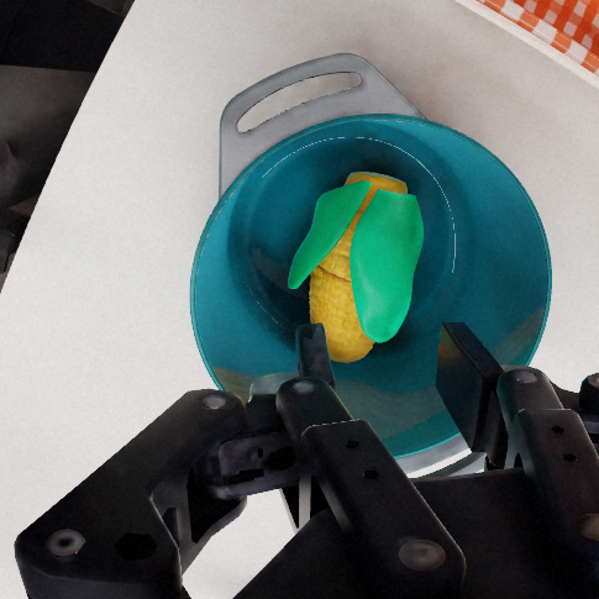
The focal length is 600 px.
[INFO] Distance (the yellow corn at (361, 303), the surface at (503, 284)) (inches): 2
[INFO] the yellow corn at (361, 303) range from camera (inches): 9
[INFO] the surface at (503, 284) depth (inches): 9
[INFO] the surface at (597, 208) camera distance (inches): 10
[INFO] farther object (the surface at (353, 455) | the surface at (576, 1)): surface at (576, 1)
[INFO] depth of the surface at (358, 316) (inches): 9
